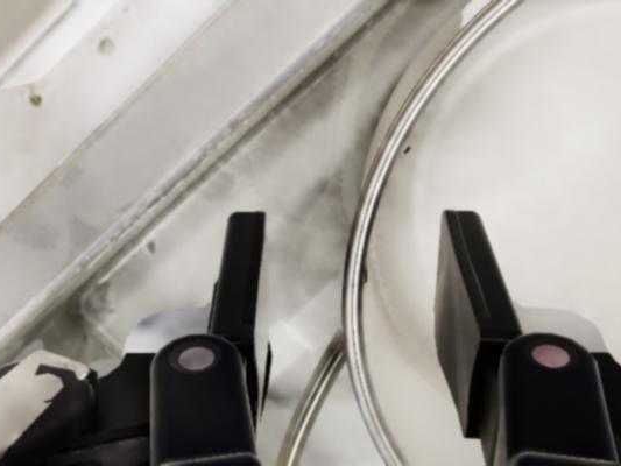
The spot at (489,205) has a depth from the camera of 7.5 in.
The spot at (526,54) has a depth from the camera of 7.0 in.
The spot at (616,126) has a depth from the camera of 7.2 in.
